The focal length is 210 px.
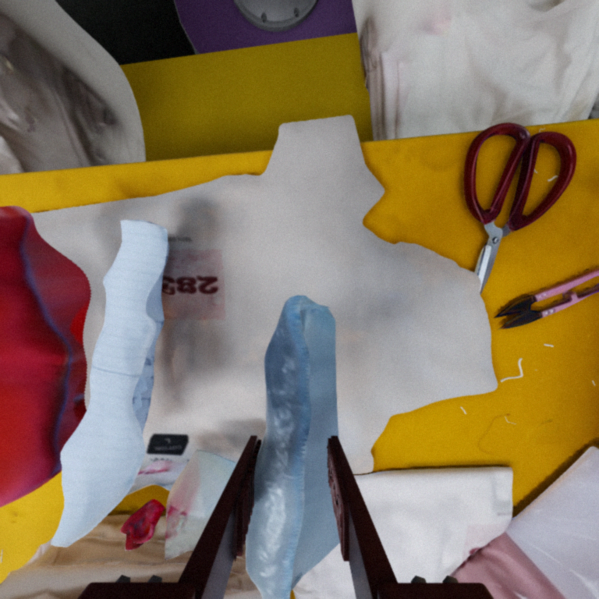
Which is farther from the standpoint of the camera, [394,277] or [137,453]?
[394,277]

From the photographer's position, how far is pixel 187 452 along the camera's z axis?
0.740ft

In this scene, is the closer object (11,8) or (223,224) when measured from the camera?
(223,224)

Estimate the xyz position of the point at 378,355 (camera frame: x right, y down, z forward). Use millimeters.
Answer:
(80, 56, 208)

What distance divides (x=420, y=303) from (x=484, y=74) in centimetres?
47.2

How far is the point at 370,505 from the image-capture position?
0.743 ft

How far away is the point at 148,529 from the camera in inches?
6.66

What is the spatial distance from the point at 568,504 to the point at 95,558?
19.26 inches

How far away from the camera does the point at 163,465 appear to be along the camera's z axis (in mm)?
203

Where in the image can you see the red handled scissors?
(532, 144)

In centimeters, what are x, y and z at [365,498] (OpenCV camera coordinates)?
(7.3, 22.0, 22.7)

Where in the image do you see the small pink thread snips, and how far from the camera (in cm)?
(568, 296), 20.0 cm

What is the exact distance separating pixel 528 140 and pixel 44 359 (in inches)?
17.27

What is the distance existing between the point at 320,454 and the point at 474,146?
281 millimetres

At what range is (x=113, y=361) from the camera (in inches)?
5.56

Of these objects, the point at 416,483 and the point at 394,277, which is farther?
the point at 416,483

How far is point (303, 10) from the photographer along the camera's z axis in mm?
541

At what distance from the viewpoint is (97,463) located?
0.137 metres

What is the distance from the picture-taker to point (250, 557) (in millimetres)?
102
